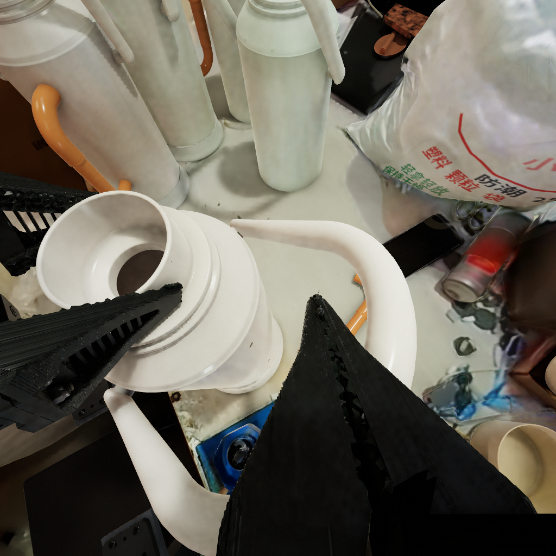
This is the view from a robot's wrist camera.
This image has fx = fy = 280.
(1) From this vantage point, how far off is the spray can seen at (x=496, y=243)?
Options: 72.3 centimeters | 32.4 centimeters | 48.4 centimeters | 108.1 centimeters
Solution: 48.4 centimeters
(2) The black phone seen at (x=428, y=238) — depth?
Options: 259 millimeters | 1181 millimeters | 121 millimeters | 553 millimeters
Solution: 553 millimeters
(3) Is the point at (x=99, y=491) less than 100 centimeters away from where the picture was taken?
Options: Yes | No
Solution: Yes
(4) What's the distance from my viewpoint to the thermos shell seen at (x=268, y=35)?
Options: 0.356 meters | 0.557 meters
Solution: 0.356 meters
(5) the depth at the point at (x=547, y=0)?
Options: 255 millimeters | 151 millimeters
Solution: 255 millimeters
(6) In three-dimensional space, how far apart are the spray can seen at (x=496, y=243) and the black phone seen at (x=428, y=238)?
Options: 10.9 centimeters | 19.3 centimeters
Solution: 10.9 centimeters
